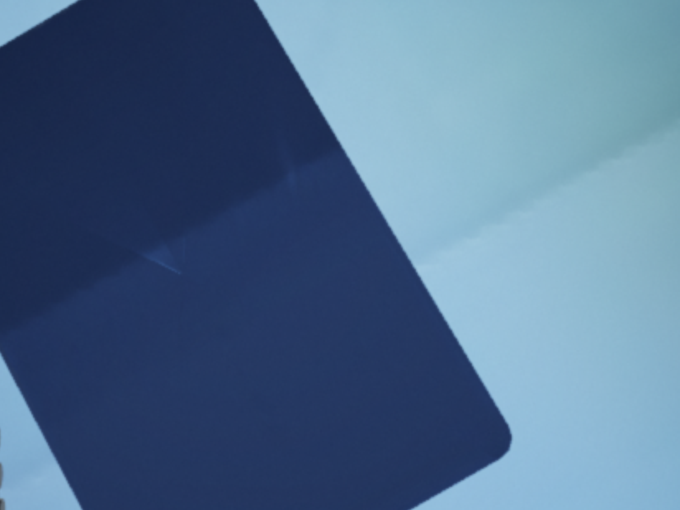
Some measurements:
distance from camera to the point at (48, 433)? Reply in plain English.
The depth of the point at (48, 433) is 63.5 cm.

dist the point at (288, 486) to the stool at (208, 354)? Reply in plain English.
The vector from the point at (288, 486) to the stool at (208, 354) has a length of 8.0 cm.

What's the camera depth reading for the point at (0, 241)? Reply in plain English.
The point at (0, 241) has a depth from the camera of 64.8 cm.

